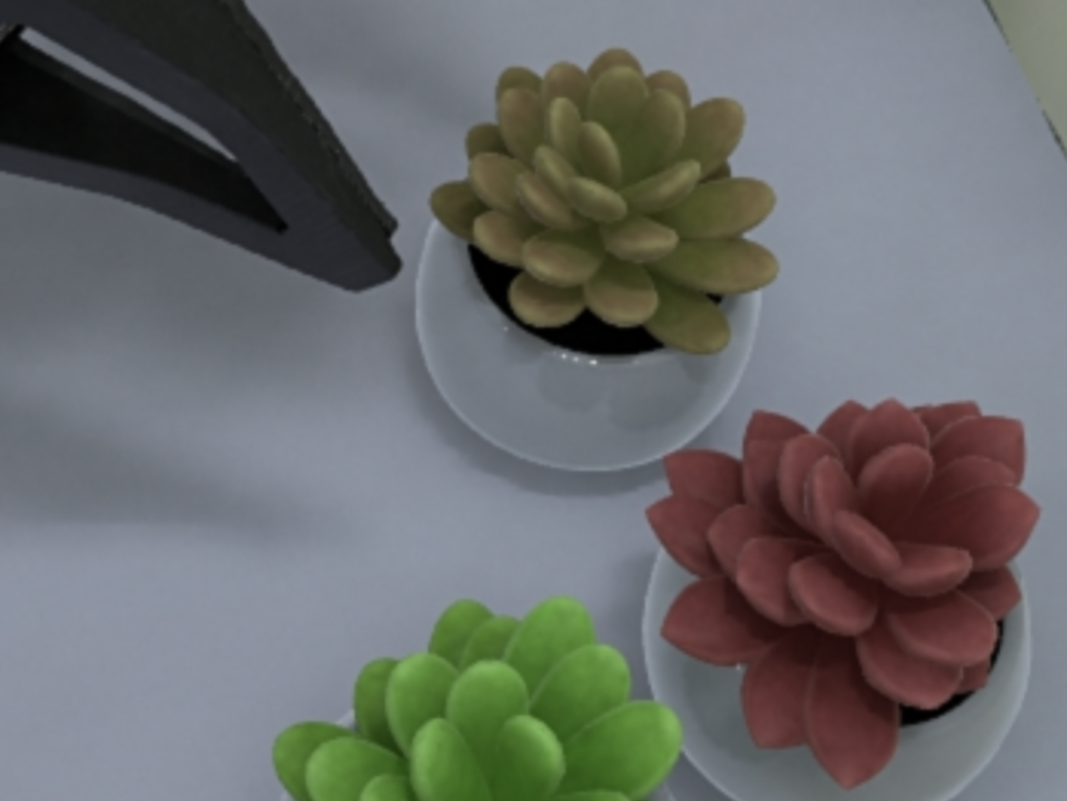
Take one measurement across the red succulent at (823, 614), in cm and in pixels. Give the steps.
True size ~ 6.2 cm
Edge pixels: (645, 610), (1029, 620)
Size in the image = sqrt((1029 - 645)**2 + (620 - 610)**2) = 384 px
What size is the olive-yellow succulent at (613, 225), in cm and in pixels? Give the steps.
True size ~ 7.4 cm
Edge pixels: (510, 452), (681, 77)
Size in the image = sqrt((681 - 510)**2 + (452 - 77)**2) = 412 px
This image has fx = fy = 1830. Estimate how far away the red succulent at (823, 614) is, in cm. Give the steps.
Depth = focal length * true size / size in the image = 1830 * 6.2 / 384 = 29.5 cm
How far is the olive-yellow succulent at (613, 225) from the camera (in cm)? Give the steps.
Depth = focal length * true size / size in the image = 1830 * 7.4 / 412 = 32.9 cm
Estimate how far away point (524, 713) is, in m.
0.247
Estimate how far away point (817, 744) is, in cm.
26.7
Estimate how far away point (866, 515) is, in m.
0.278
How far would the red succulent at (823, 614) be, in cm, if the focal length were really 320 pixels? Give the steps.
Depth = focal length * true size / size in the image = 320 * 6.2 / 384 = 5.2 cm
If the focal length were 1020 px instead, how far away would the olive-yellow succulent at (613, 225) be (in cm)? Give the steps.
Depth = focal length * true size / size in the image = 1020 * 7.4 / 412 = 18.3 cm
